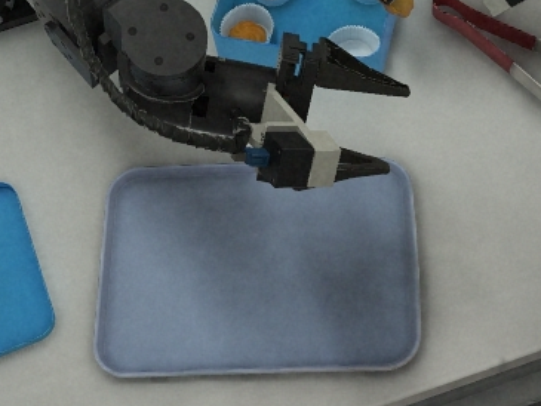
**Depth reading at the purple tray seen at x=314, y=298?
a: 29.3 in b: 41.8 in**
b: 41.8 in

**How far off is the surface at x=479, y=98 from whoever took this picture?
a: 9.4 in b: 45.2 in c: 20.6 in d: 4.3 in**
b: 45.2 in

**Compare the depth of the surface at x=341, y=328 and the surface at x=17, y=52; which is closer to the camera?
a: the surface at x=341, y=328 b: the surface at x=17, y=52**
a: the surface at x=341, y=328

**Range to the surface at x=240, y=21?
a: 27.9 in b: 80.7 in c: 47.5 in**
c: 47.5 in

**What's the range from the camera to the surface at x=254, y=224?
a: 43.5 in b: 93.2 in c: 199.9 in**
a: 43.5 in

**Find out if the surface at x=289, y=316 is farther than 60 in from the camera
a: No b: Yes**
a: No

